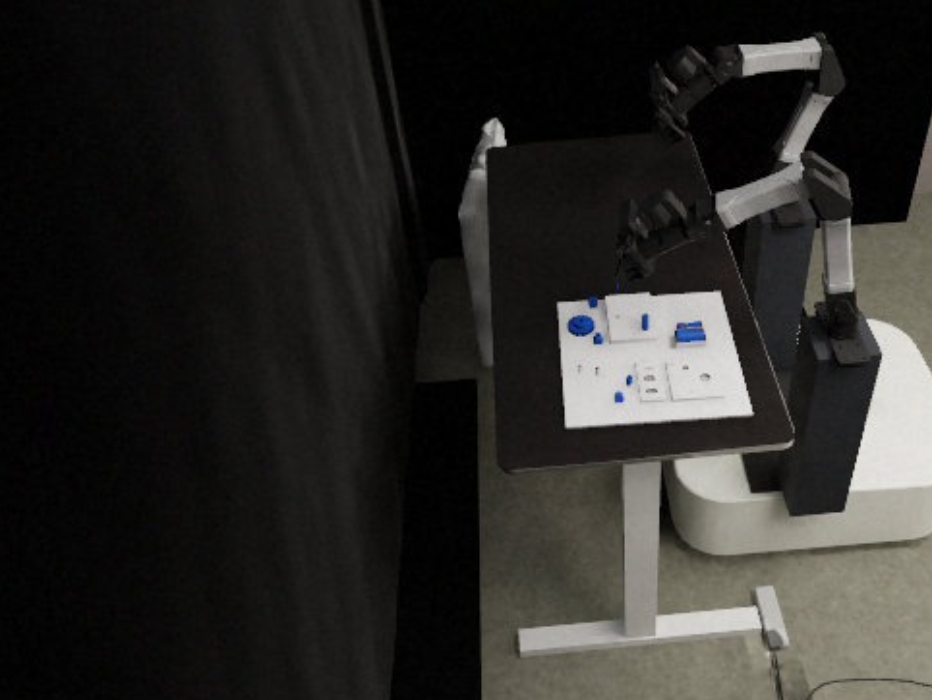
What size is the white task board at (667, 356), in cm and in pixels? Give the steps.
Physical span ~ 38.5 cm
Opposite edges: (561, 364), (736, 352)
Span in pixels = sqrt((736 - 561)**2 + (364 - 352)**2) = 175 px
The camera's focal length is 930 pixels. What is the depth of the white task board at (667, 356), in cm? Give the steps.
Depth = focal length * physical span / span in pixels = 930 * 38.5 / 175 = 204.6 cm
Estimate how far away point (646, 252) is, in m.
1.941
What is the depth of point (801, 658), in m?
2.405
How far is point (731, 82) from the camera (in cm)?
328.8
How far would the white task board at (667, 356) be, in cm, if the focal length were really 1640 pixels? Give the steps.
Depth = focal length * physical span / span in pixels = 1640 * 38.5 / 175 = 360.8 cm
